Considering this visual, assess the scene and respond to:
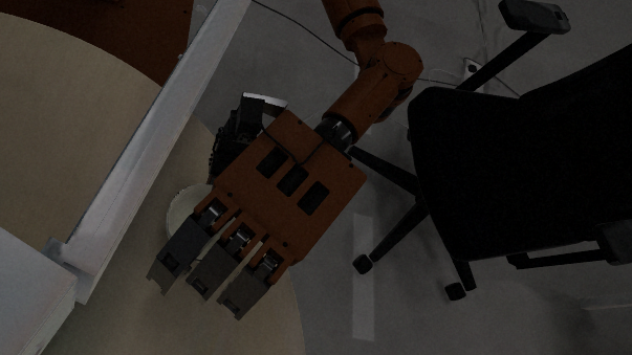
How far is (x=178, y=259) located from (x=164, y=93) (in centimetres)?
16.9

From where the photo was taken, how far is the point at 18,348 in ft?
0.908

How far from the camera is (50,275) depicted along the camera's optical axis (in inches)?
11.75

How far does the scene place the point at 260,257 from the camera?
429mm

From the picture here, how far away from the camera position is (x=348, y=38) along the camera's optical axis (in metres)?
0.627

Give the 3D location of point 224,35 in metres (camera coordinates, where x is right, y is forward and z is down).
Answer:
(-0.095, 0.445, -0.147)

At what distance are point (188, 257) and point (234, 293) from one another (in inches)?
2.33

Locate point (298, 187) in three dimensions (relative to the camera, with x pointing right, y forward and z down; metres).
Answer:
(-0.021, 0.470, 0.010)

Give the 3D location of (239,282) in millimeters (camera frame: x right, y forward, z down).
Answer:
(-78, 446, 102)

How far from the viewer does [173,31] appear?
3.967 feet

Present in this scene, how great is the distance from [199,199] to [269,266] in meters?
0.203

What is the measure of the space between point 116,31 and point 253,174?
35.61 inches

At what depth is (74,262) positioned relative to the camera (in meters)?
0.311

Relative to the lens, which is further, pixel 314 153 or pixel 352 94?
pixel 352 94

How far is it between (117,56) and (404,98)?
0.833m

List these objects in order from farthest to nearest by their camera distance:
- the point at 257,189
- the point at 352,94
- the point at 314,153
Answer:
1. the point at 352,94
2. the point at 314,153
3. the point at 257,189

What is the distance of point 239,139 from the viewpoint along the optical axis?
1.615 feet

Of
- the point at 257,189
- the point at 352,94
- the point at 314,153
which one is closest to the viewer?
the point at 257,189

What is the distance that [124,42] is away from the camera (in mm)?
1125

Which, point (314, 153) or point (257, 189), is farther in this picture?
point (314, 153)

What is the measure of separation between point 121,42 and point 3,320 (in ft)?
3.318

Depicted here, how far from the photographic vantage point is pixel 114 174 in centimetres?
34.5
